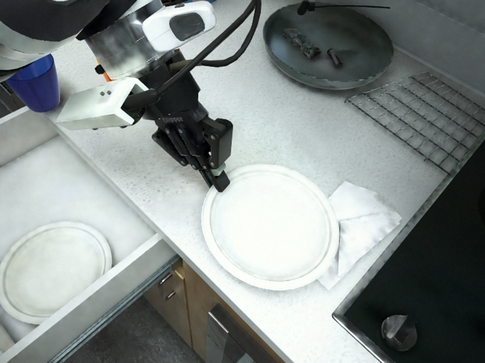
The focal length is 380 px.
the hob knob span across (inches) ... 1.6
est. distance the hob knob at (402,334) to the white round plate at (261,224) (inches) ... 8.1
